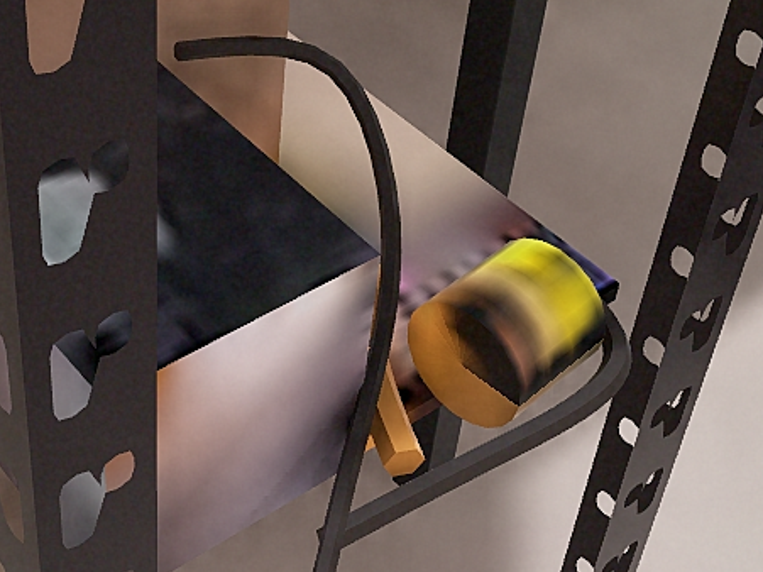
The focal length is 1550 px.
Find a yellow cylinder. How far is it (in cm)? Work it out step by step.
Position in the image: (560, 315)
Edges: (430, 390), (583, 271)
Apparent size = sqrt((583 - 430)**2 + (390 - 271)**2) = 194 px
Physical size ~ 6.8 cm
Depth = focal length * physical size / apparent size = 1550 * 6.8 / 194 = 54.3 cm
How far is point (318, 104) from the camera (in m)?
0.682
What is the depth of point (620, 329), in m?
0.549
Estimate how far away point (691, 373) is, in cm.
59.1
